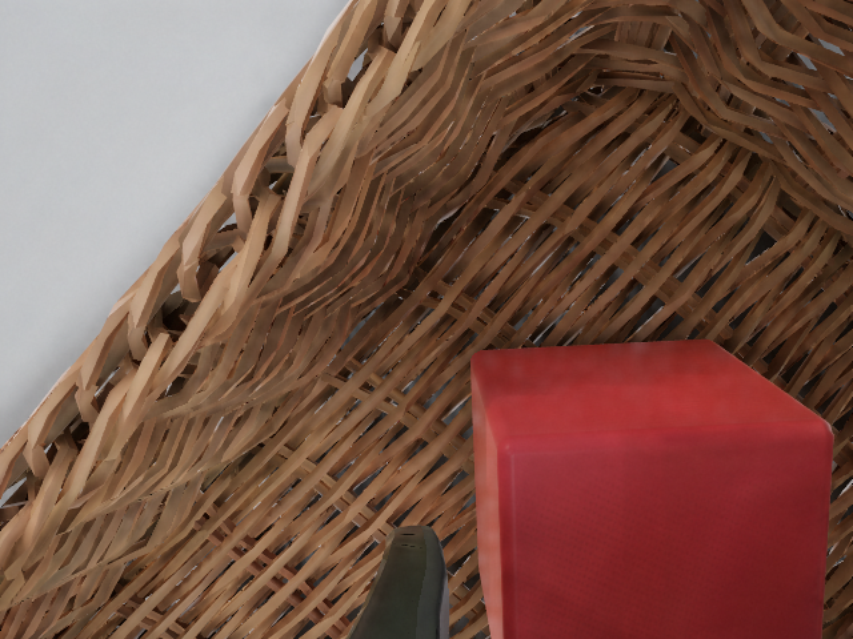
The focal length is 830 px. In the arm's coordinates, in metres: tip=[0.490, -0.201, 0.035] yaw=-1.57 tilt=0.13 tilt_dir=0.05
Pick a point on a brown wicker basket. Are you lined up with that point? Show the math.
Brown wicker basket: at (364, 160)
Spot straight below the gripper: (692, 550)
Gap right in the image ≈ -0.046 m
Gap up in the image ≈ 0.059 m
Image right, in the arm's axes = (cos(yaw), sin(yaw)) = (cos(-1.57), sin(-1.57)) = (0.001, -1.000)
Image up, in the arm's axes = (-sin(yaw), cos(yaw)) = (1.000, 0.001)
Move = gap right * image right + gap up * image up = -0.046 * (0.001, -1.000) + 0.059 * (1.000, 0.001) = (0.059, 0.046) m
New position = tip + move = (0.490, -0.201) + (0.059, 0.046) = (0.549, -0.155) m
Distance to move = sqrt(0.059^2 + 0.046^2) = 0.075 m
Lined up (within 0.02 m)? 0.075 >= 0.02, so no
